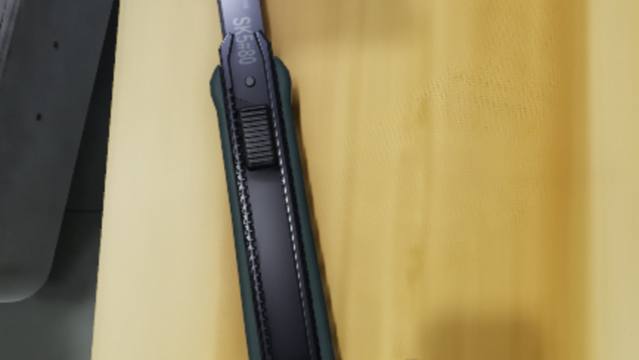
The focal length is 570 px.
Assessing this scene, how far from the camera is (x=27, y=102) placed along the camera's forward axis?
58.3 cm

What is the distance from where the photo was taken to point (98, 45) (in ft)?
2.385

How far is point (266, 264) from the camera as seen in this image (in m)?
0.234

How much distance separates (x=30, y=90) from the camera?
23.05 inches

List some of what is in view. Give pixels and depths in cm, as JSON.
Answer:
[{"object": "black utility knife", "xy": [303, 344], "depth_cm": 22.8}]

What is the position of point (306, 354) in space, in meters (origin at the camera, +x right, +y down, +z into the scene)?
(-0.006, 0.071, 0.228)

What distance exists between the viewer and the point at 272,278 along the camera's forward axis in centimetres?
23.3

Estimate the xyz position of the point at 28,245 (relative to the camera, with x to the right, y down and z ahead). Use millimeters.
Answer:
(-324, 74, 628)

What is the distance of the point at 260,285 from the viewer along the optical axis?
229 millimetres

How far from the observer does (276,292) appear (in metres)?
0.232

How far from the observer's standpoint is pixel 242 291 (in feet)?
0.744
